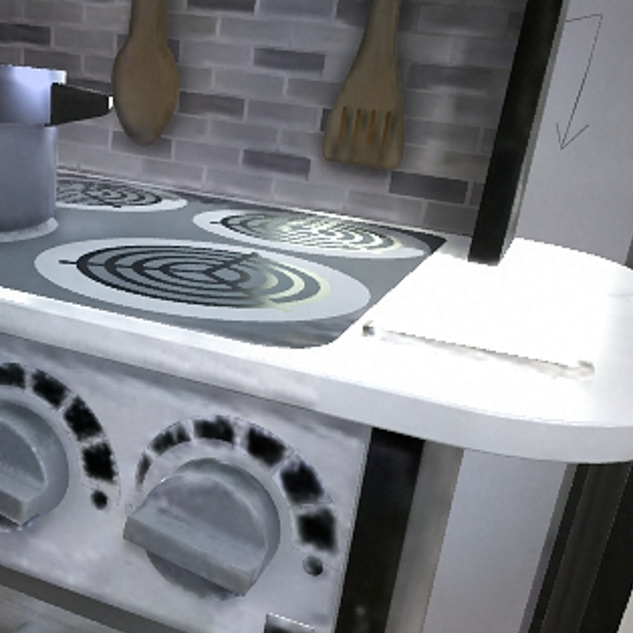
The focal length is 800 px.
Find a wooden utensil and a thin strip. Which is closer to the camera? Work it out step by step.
Wooden utensil: at (363, 105), depth ~ 43.3 cm
Thin strip: at (563, 365), depth ~ 20.9 cm
Depths: 20.9 < 43.3
Closer: thin strip
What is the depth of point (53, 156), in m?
0.322
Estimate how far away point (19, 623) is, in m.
0.285
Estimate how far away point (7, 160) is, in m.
0.292
